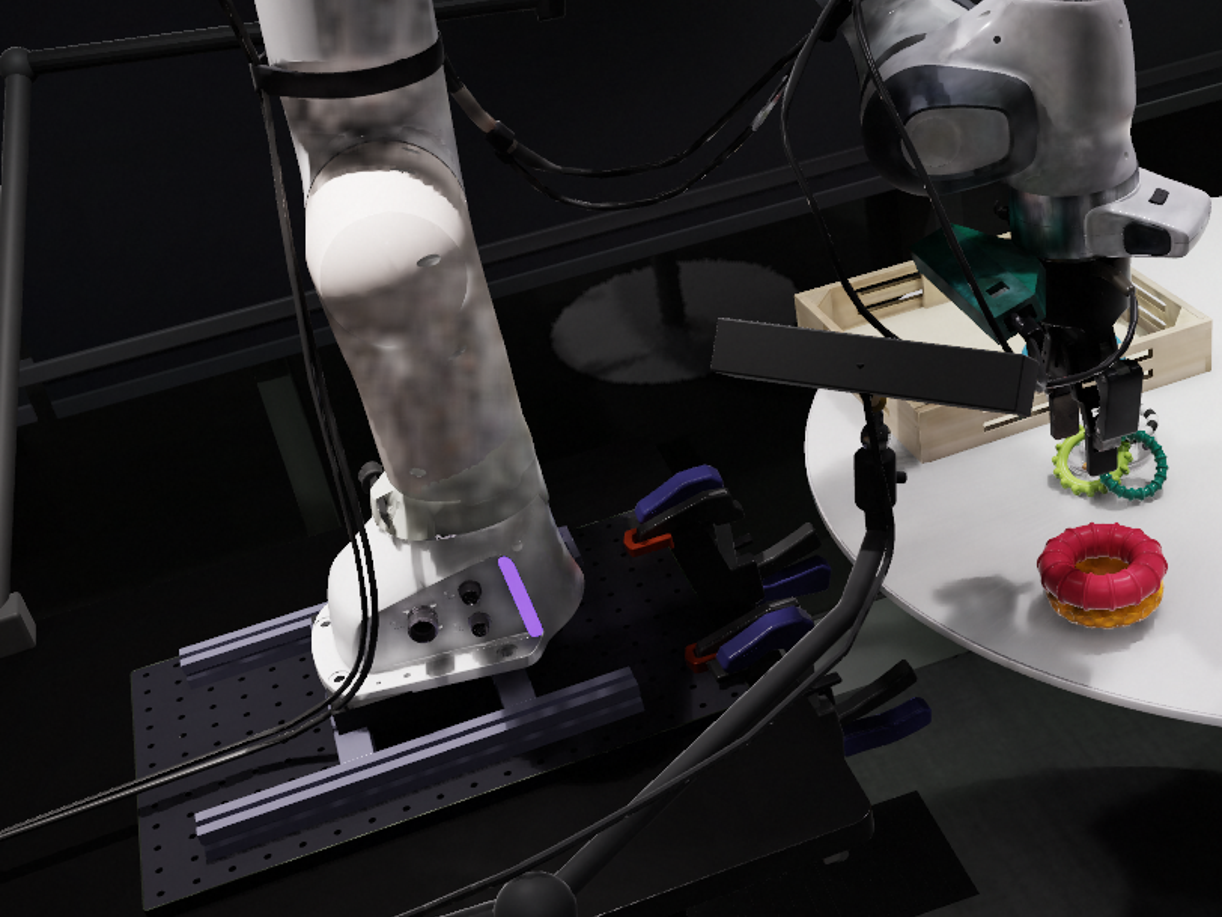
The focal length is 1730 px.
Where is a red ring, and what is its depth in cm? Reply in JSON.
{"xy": [1084, 547], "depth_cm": 131.9}
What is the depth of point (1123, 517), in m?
1.423
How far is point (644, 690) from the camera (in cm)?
132.6
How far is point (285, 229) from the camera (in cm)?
114.5
